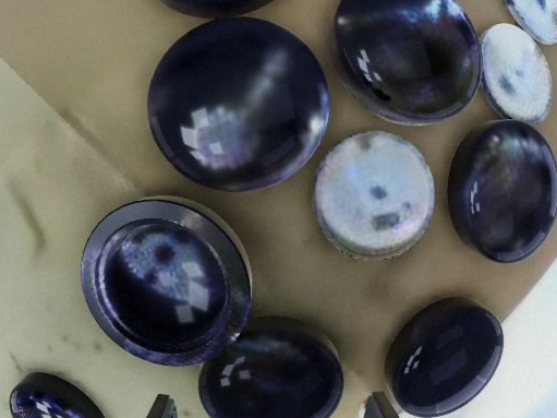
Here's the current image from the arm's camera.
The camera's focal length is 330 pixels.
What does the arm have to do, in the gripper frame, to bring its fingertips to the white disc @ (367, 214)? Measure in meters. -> Using the gripper's own axes, the move from the fingertips to the white disc @ (367, 214) is 0.04 metres to the right, 0.07 metres up and 0.02 metres forward.
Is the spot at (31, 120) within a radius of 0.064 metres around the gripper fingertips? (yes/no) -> no
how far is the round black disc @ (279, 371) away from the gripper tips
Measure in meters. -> The Euclidean distance from the gripper fingertips to the round black disc @ (279, 371) is 0.02 metres.
